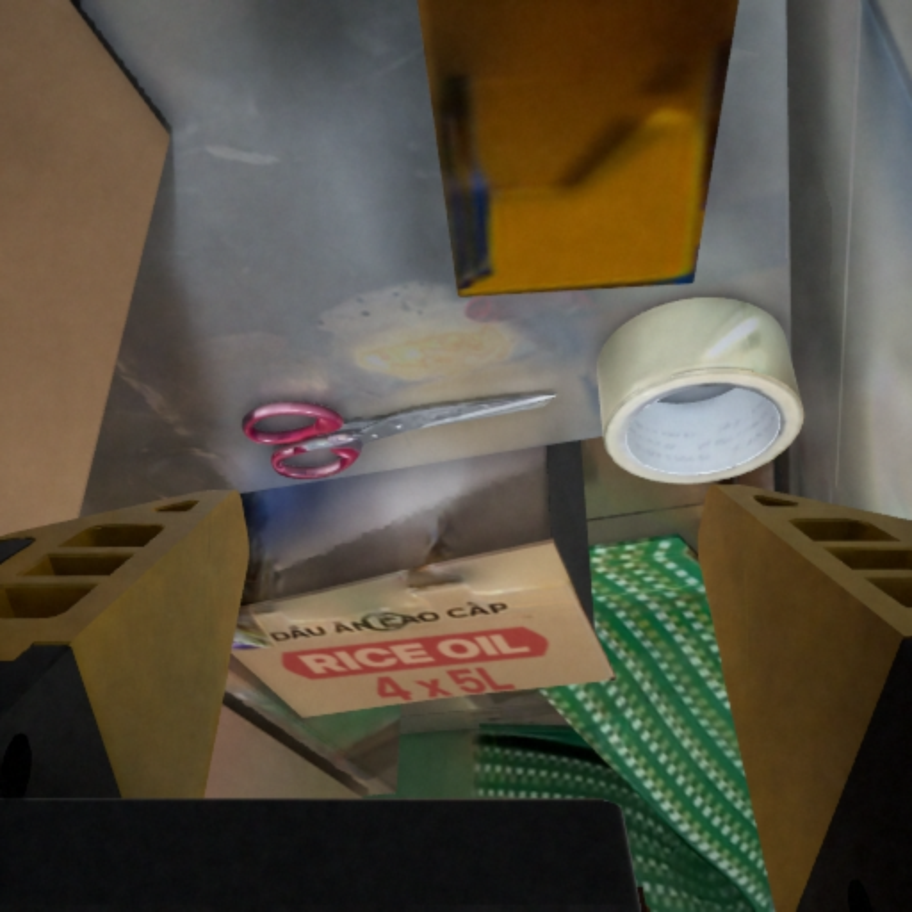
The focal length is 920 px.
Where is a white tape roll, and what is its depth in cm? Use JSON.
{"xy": [708, 446], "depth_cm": 49.9}
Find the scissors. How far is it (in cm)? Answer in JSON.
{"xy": [330, 435], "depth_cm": 54.5}
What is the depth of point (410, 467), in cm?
59.9
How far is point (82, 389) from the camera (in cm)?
28.9
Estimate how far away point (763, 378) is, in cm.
42.5
